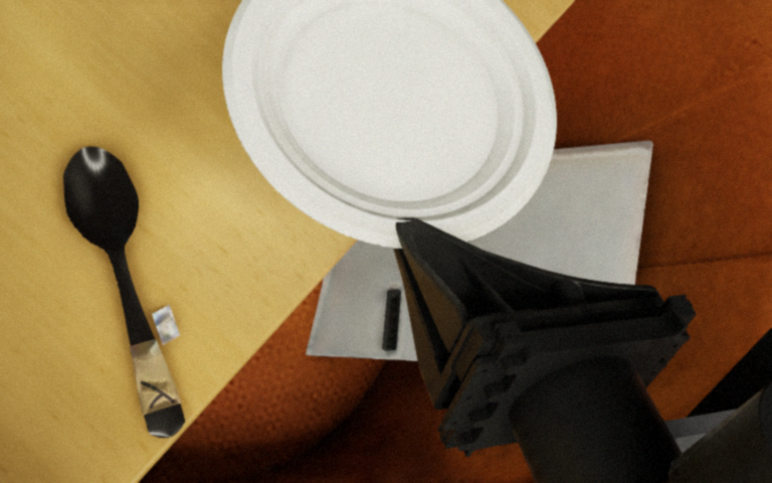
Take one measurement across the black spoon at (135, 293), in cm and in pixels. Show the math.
Real size ≈ 15.8 cm
Edges: (81, 148), (183, 422)
Apparent size = √((183 - 81)² + (422 - 148)²) = 292 px
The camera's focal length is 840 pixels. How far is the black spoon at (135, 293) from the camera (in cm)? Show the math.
Depth = focal length · real size / apparent size = 840 · 15.8 / 292 = 45.5 cm
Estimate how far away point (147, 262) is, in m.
0.458
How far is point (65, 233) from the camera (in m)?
0.449
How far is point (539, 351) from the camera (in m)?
0.315
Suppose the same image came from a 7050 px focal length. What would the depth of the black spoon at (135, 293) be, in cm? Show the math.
Depth = focal length · real size / apparent size = 7050 · 15.8 / 292 = 381.5 cm
